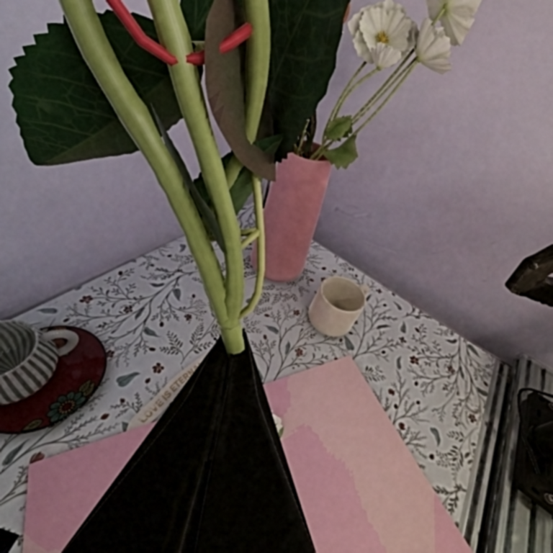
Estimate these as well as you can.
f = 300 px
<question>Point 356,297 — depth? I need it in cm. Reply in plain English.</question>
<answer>That's 59cm.</answer>
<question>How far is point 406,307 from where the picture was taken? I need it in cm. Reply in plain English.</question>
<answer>It's roughly 69cm from the lens.</answer>
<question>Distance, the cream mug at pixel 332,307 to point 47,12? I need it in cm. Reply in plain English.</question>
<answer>About 53cm.</answer>
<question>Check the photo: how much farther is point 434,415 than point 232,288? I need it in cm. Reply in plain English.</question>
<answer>45cm, approximately.</answer>
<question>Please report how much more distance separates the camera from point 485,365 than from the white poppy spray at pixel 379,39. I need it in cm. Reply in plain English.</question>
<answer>Point 485,365 sits 21cm further back.</answer>
